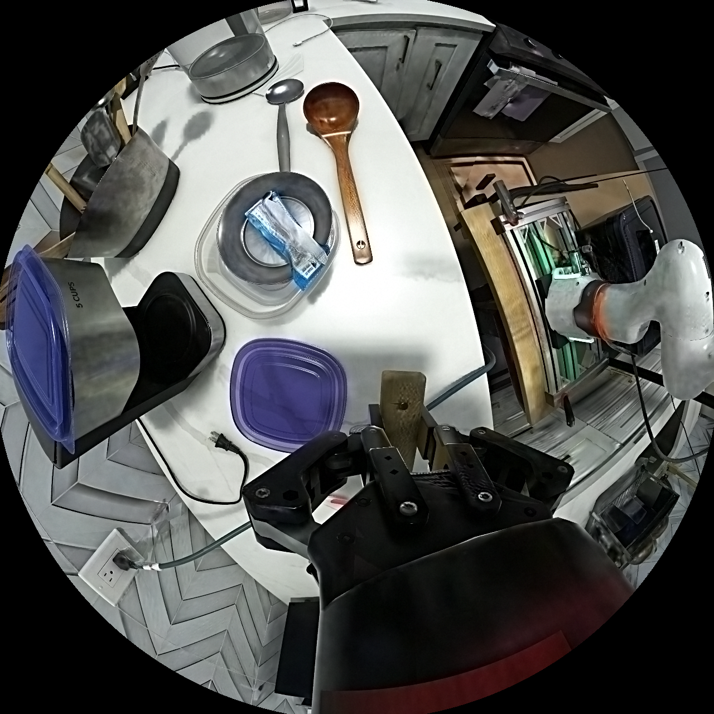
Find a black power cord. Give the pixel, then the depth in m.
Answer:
(220, 442), 0.341 m

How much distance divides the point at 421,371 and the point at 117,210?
19.18 inches

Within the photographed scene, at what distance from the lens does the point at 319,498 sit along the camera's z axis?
0.10m

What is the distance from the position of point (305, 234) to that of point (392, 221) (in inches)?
5.71

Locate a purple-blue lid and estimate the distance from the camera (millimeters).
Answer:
(291,414), 344 millimeters

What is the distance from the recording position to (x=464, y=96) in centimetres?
50.6

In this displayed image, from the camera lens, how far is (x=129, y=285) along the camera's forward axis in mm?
298

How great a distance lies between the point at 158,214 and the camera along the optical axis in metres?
0.26

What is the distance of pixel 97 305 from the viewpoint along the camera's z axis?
0.378 feet

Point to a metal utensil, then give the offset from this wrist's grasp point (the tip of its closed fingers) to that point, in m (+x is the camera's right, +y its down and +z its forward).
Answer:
[288, 90], offset (-0.140, -0.484, 0.069)

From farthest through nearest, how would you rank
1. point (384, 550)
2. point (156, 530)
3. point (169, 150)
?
point (156, 530)
point (169, 150)
point (384, 550)

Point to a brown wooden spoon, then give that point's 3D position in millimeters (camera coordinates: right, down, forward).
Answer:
(336, 124), at (-29, -337, 251)

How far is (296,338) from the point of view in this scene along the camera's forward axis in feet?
1.07

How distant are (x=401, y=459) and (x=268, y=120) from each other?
0.47m

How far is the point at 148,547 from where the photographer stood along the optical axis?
0.24 m

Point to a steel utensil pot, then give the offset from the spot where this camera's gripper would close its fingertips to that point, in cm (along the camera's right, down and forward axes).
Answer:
(137,207), offset (-33.6, -25.2, 4.6)

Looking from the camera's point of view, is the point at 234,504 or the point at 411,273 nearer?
the point at 411,273

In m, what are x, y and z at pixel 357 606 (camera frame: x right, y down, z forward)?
(0.000, 0.043, 0.028)

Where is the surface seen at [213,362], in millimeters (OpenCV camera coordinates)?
(-211, 8, 329)

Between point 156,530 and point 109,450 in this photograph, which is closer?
point 109,450

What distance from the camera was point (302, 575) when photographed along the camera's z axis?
441mm

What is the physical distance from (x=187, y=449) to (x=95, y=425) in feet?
0.89
